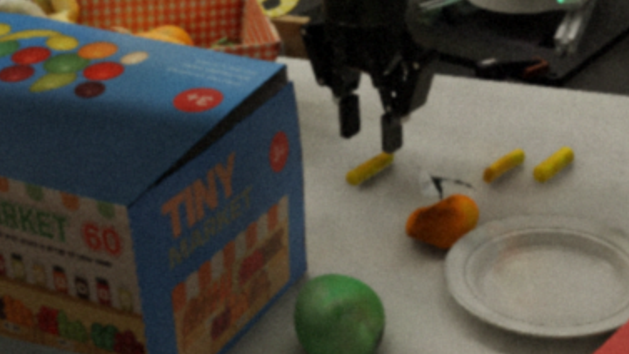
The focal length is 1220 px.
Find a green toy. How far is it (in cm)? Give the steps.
Position in the image: (326, 303)
Endpoints: (293, 323), (385, 323)
Apparent size = 385 - 293 = 92 px
True size ≈ 6.5 cm
Distance = focal length × true size / apparent size = 1220 × 6.5 / 92 = 86.2 cm
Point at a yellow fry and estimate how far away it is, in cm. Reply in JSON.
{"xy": [387, 159], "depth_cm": 108.8}
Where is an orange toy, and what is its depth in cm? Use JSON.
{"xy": [461, 209], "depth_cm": 95.2}
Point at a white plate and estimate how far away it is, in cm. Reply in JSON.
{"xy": [603, 281], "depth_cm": 91.0}
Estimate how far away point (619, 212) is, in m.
1.005
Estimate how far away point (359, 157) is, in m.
1.112
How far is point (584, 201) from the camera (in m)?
1.025
